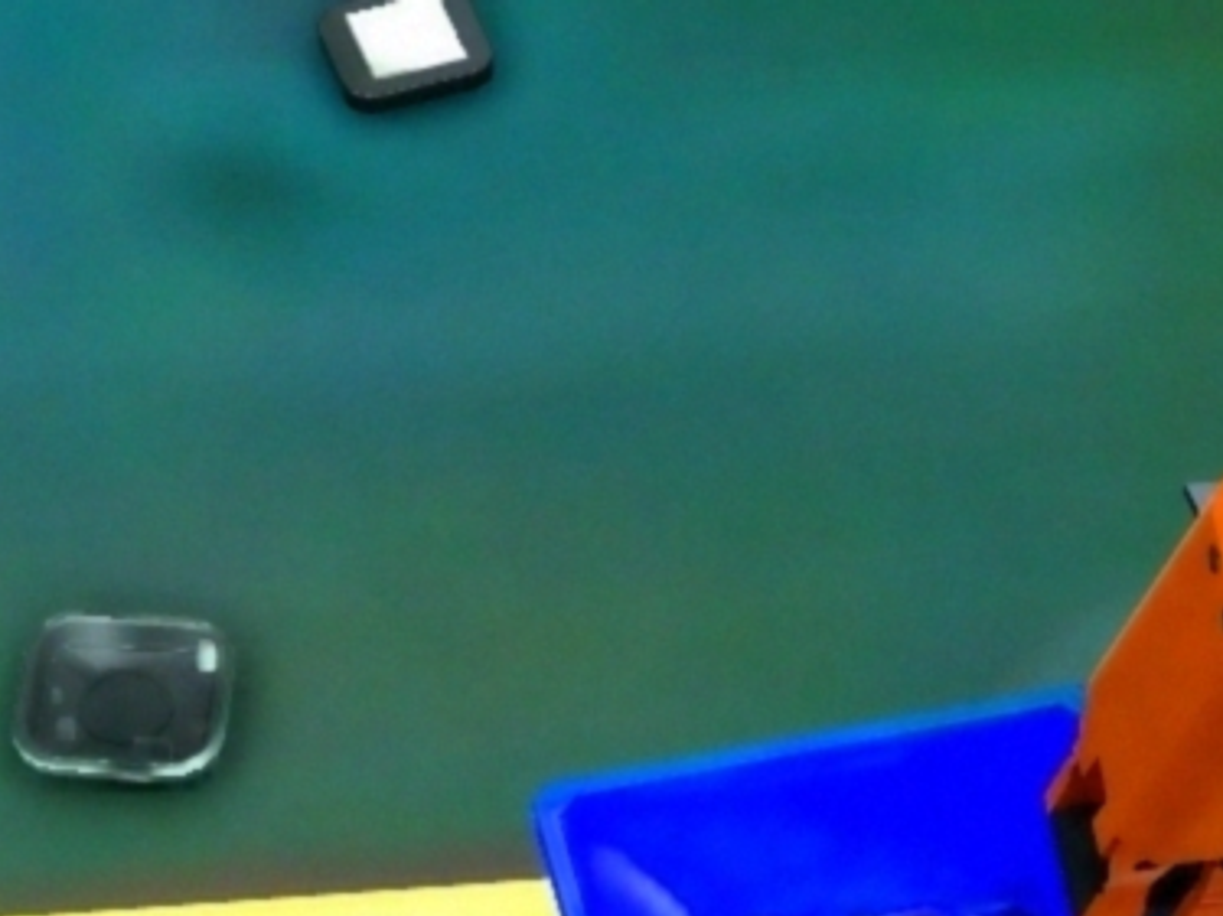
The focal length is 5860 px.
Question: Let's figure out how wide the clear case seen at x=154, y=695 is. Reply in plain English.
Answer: Edge to edge, the clear case seen at x=154, y=695 spans 0.05 m.

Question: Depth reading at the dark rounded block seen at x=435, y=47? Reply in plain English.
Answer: Along the camera's viewing axis, the dark rounded block seen at x=435, y=47 is 1.56 m out.

